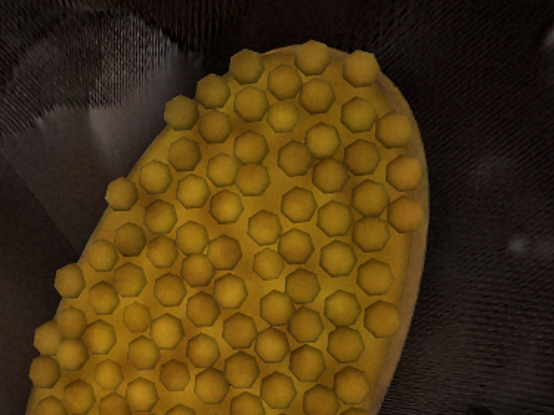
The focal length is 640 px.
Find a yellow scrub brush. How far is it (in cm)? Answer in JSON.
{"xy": [182, 316], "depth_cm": 11.6}
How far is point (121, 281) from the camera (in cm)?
11.6
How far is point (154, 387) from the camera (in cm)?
11.7
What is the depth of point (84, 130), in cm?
15.6
